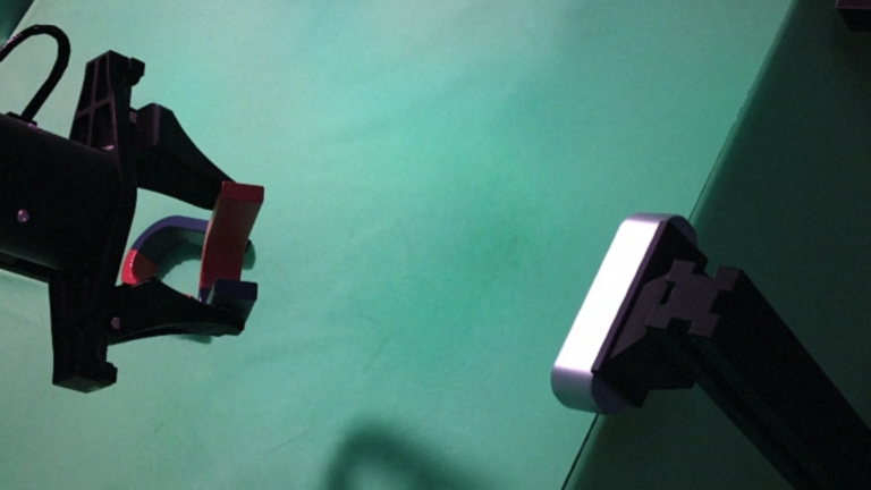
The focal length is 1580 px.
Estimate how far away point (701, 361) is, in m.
0.598
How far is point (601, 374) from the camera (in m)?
0.610
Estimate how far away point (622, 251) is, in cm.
64.2
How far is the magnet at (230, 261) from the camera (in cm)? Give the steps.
Actual size ≈ 6.1 cm
Edges: (225, 309), (239, 182)
Size in pixels = √((239 − 225)² + (309 − 182)²) = 128 px
Distance = focal length × actual size ÷ size in pixels = 1580 × 6.1 ÷ 128 = 75.3 cm
